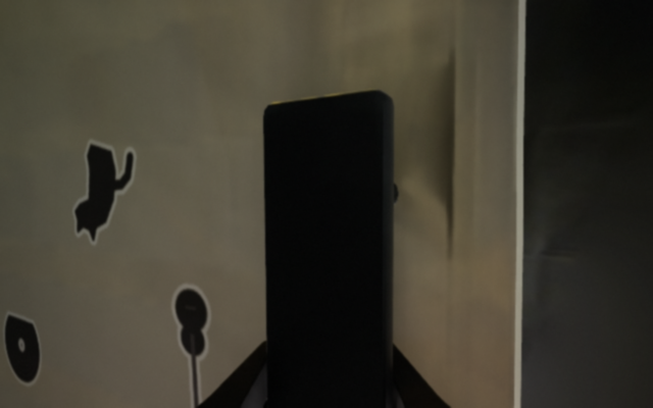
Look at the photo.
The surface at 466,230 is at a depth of 107 millimeters.
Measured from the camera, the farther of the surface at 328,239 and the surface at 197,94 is the surface at 197,94.
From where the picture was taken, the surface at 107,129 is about 183 millimeters away.
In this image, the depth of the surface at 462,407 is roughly 110 millimeters.
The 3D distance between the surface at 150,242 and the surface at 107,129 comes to 57 millimeters.
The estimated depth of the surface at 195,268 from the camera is 157 millimeters.
